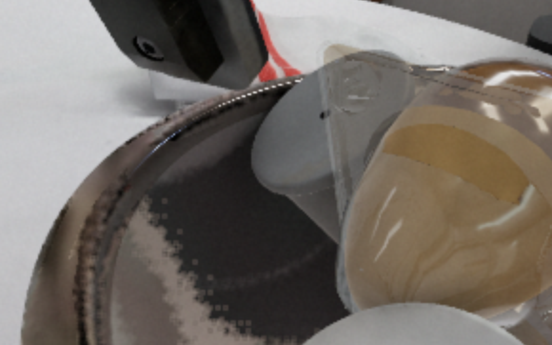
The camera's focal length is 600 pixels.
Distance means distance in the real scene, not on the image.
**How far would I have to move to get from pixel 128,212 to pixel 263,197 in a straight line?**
That's roughly 5.8 centimeters.

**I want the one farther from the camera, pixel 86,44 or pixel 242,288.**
It would be pixel 86,44.

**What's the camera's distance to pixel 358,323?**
8.7 centimeters.

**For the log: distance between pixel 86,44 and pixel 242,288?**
Roughly 35.9 centimeters in a straight line.

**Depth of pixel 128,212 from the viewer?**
Approximately 11.0 centimeters.

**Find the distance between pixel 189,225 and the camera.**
About 13.6 centimeters.

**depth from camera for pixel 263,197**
The depth is 16.3 centimeters.

